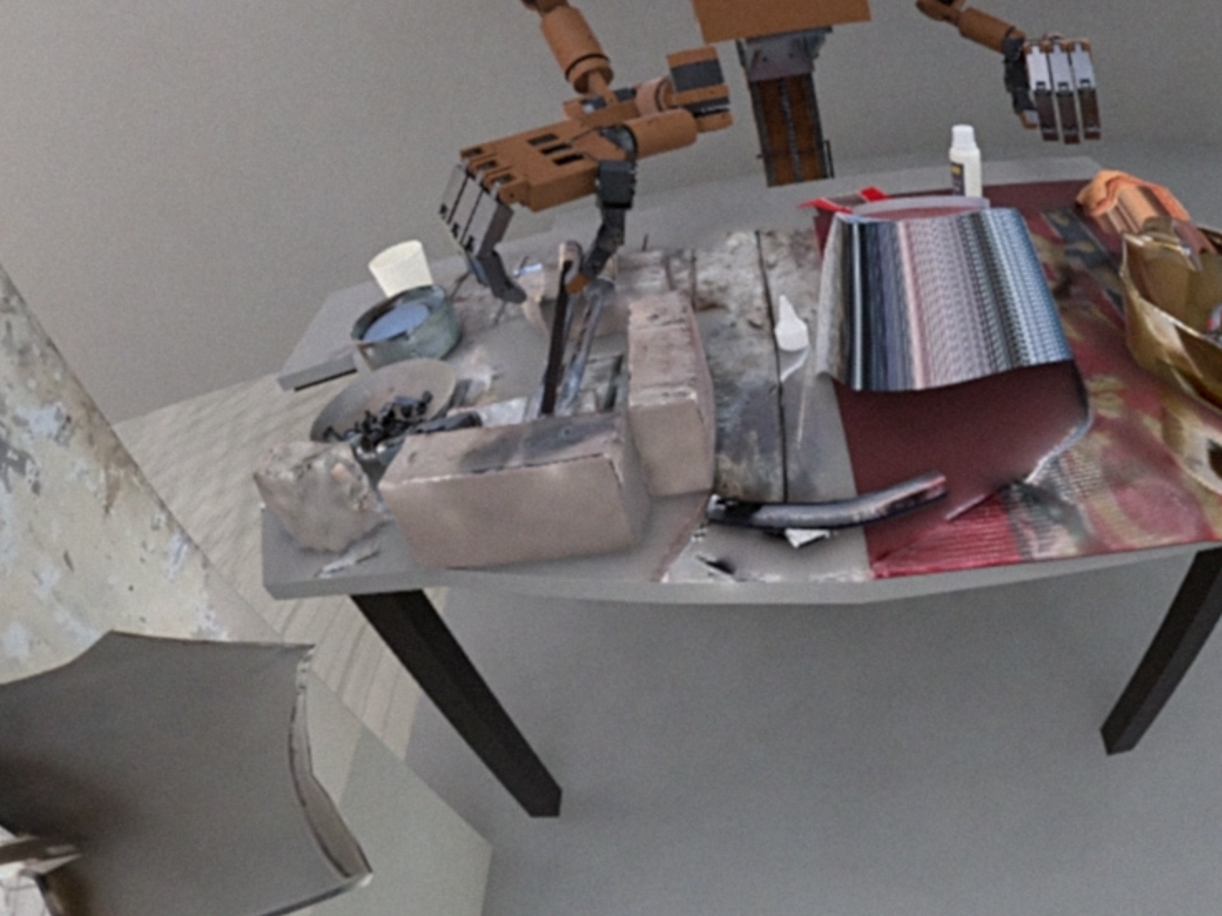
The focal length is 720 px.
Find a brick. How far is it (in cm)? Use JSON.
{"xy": [664, 414], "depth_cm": 61.2}
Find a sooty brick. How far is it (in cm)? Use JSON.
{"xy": [587, 501], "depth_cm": 61.2}
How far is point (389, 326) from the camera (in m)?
1.072
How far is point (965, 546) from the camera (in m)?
0.527
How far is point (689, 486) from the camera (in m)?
0.674
